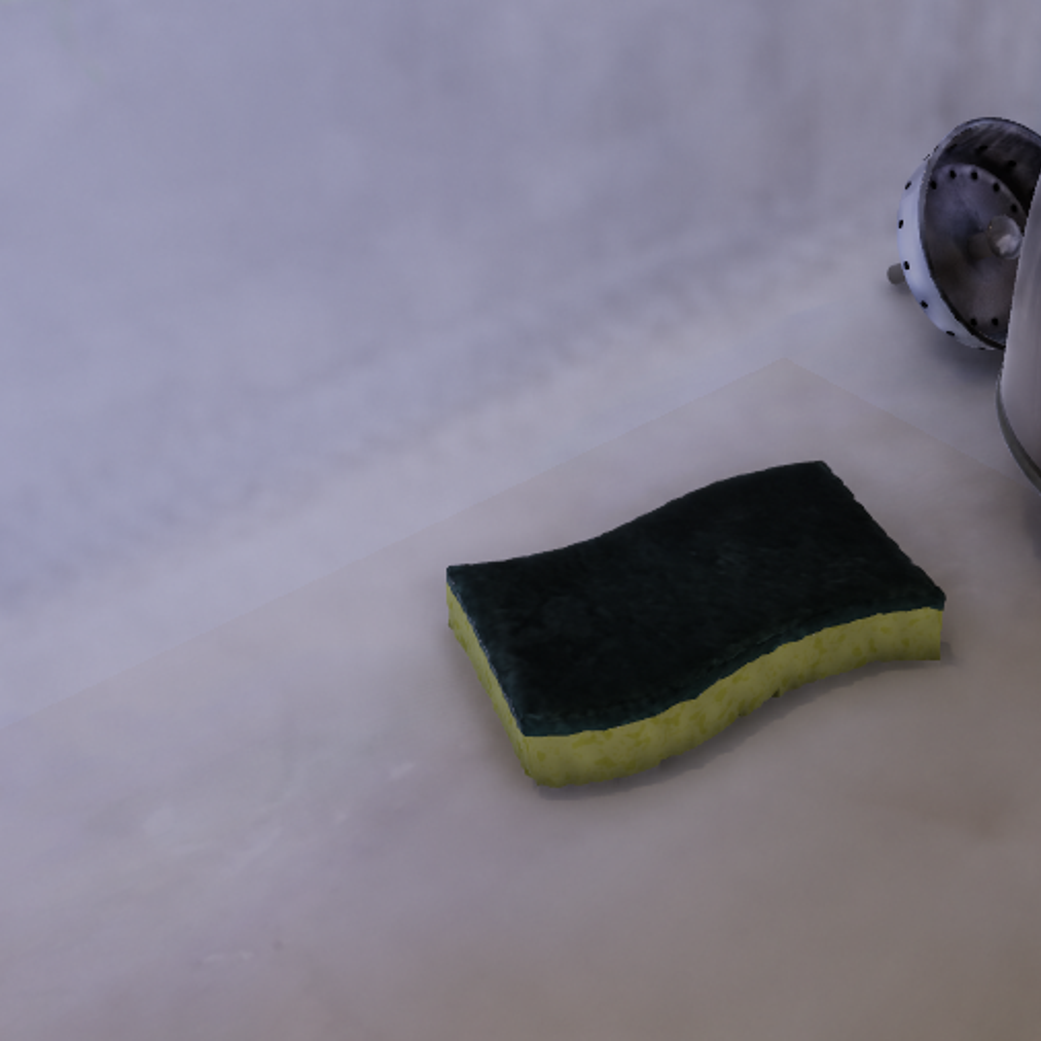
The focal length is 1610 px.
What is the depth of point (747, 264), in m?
0.59
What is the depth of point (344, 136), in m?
0.47
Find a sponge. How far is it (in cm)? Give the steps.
Position in the image: (797, 589)
Opposite edges: (483, 688), (904, 554)
Span in the image = sqrt((904 - 483)^2 + (688 - 554)^2) = 442 px
Actual span ≈ 11.3 cm
Distance from the camera = focal length * actual span / span in the image = 1610 * 11.3 / 442 = 41.2 cm
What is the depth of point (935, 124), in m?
0.64
